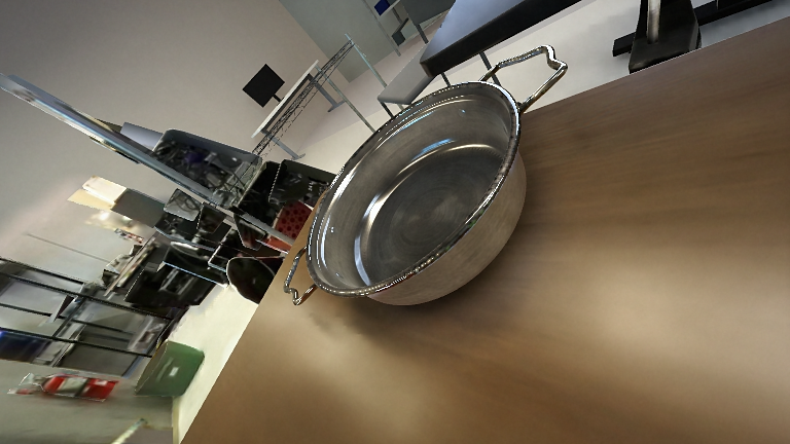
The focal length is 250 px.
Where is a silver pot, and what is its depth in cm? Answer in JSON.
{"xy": [422, 177], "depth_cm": 13.8}
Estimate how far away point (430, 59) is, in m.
0.221
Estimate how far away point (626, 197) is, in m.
0.069
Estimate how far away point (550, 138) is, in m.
0.097
